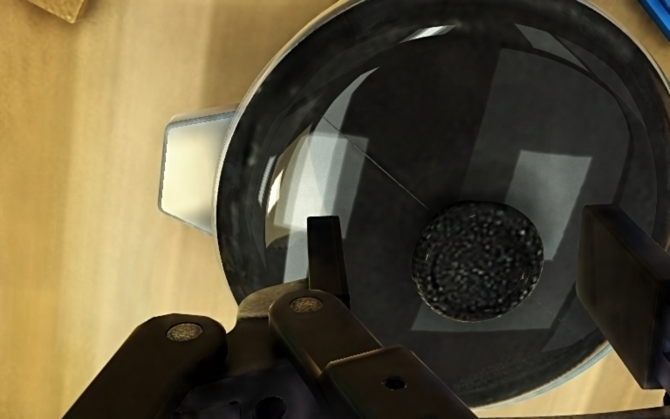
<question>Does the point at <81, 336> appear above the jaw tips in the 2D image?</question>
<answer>No.</answer>
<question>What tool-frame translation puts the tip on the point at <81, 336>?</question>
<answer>The move is 115 millimetres to the left, 79 millimetres down and 100 millimetres forward.</answer>
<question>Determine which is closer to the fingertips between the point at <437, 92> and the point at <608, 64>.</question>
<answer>It's the point at <437, 92>.</answer>
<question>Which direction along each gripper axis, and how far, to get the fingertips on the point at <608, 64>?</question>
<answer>In the gripper frame, the offset from the fingertips to the point at <608, 64> is 37 millimetres to the right, 36 millimetres up and 21 millimetres forward.</answer>
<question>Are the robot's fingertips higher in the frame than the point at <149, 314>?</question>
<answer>Yes.</answer>
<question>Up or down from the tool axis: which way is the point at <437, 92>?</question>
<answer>For pointing at the point at <437, 92>, the required vertical shift in the gripper frame is up.</answer>
